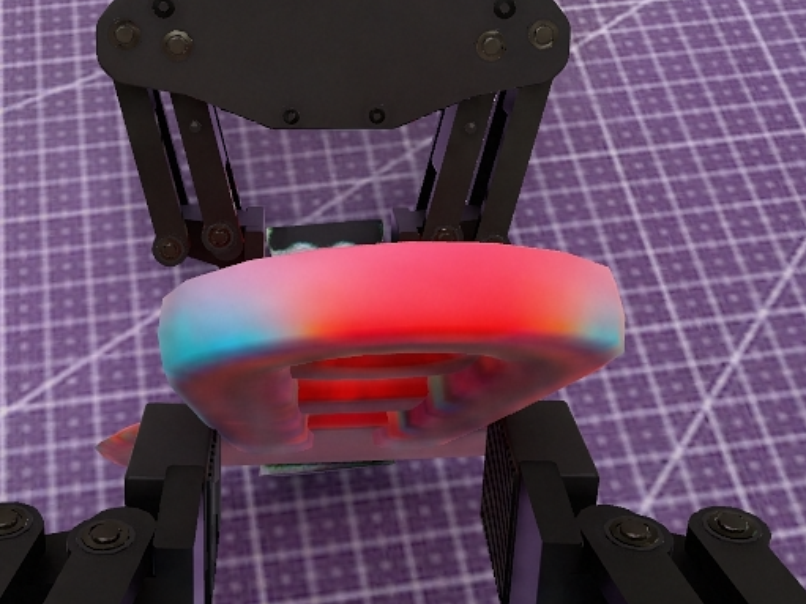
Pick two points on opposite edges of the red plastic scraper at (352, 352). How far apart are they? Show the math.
Physical span ≈ 3.4 cm
Edge pixels: (162, 361), (624, 341)
Span in pixels = √((624 − 162)² + (361 − 341)²) = 462 px
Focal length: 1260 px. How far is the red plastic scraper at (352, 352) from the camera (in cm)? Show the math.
Depth = focal length × physical span / span in pixels = 1260 × 3.4 / 462 = 9.3 cm
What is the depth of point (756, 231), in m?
0.298
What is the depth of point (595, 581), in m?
0.118
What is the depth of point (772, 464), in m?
0.263
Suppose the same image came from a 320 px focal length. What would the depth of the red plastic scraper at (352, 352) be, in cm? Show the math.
Depth = focal length × physical span / span in pixels = 320 × 3.4 / 462 = 2.4 cm
